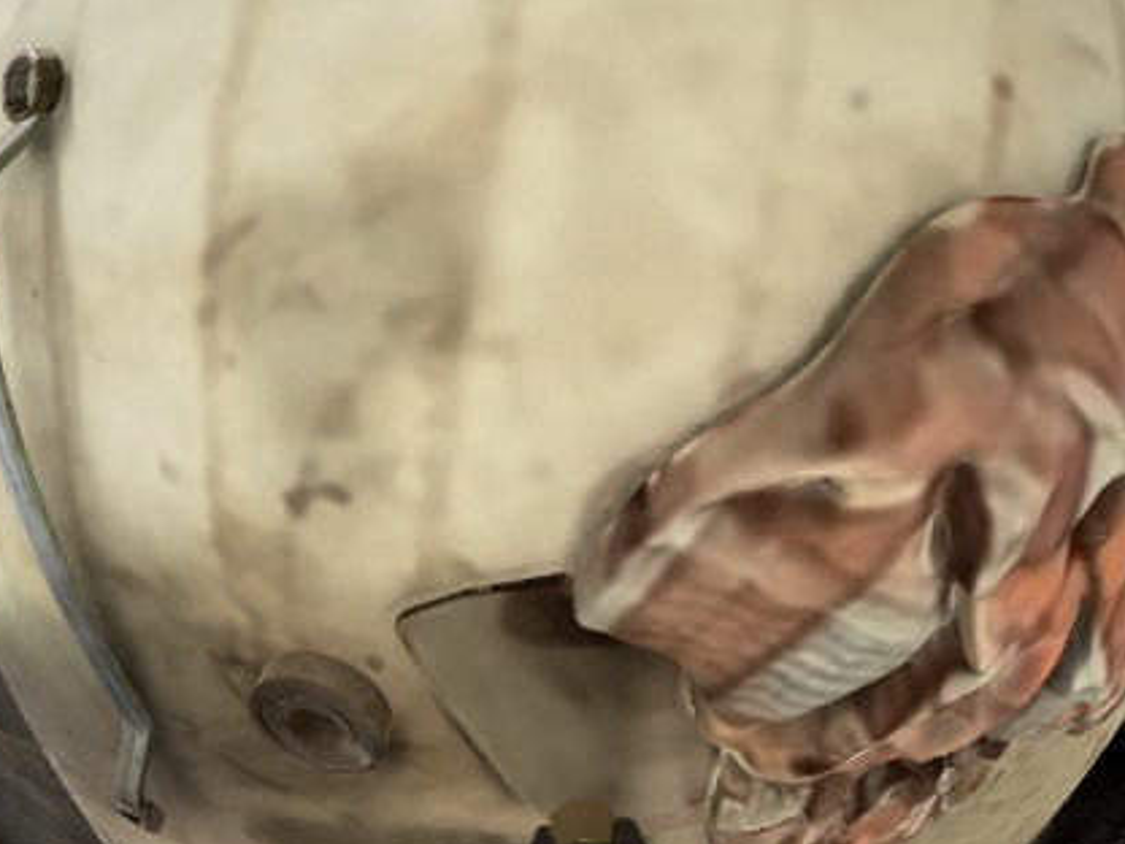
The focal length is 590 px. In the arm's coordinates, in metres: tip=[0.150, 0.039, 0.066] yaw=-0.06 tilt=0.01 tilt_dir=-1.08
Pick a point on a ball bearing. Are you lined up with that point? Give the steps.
Ball bearing: pixel (288, 729)
Going straight down, the gripper lands at: (579, 704)
Error right in the picture ≈ -0.071 m
Error up in the picture ≈ -0.008 m
Picture right, in the arm's axes = (cos(yaw), sin(yaw)) = (cos(-0.06), sin(-0.06)) = (0.998, -0.060)
Picture up, in the arm's axes = (-sin(yaw), cos(yaw)) = (0.060, 0.998)
Move = error right · picture right + error up · picture up = -0.071 · (0.998, -0.060) + (-0.008) · (0.060, 0.998) = (-0.071, -0.004) m
Goal = tip + move = (0.150, 0.039) + (-0.071, -0.004) = (0.079, 0.035) m
Distance to move = √((-0.071)² + (-0.004)²) = 0.071 m
Lined up (within 0.02 m)? 0.071 ≥ 0.02, so no
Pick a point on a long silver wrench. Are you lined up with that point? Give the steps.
Long silver wrench: pixel (4, 442)
Going straight down, the gripper lands at: (579, 704)
Error right in the picture ≈ -0.123 m
Error up in the picture ≈ 0.069 m
Picture right, in the arm's axes = (cos(yaw), sin(yaw)) = (cos(-0.06), sin(-0.06)) = (0.998, -0.060)
Picture up, in the arm's axes = (-sin(yaw), cos(yaw)) = (0.060, 0.998)
Move = error right · picture right + error up · picture up = -0.123 · (0.998, -0.060) + 0.069 · (0.060, 0.998) = (-0.119, 0.076) m
Goal = tip + move = (0.150, 0.039) + (-0.119, 0.076) = (0.031, 0.115) m
Distance to move = √((-0.119)² + 0.076²) = 0.141 m
Lined up (within 0.02 m)? 0.141 ≥ 0.02, so no
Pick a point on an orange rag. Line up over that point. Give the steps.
Orange rag: pixel (931, 582)
Going straight down, the gripper lands at: (579, 704)
Error right in the picture ≈ 0.057 m
Error up in the picture ≈ 0.049 m
Picture right, in the arm's axes = (cos(yaw), sin(yaw)) = (cos(-0.06), sin(-0.06)) = (0.998, -0.060)
Picture up, in the arm's axes = (-sin(yaw), cos(yaw)) = (0.060, 0.998)
Move = error right · picture right + error up · picture up = 0.057 · (0.998, -0.060) + 0.049 · (0.060, 0.998) = (0.060, 0.045) m
Goal = tip + move = (0.150, 0.039) + (0.060, 0.045) = (0.210, 0.084) m
Distance to move = √(0.060² + 0.045²) = 0.075 m
Lined up before the move (within 0.02 m)? 0.075 ≥ 0.02, so no
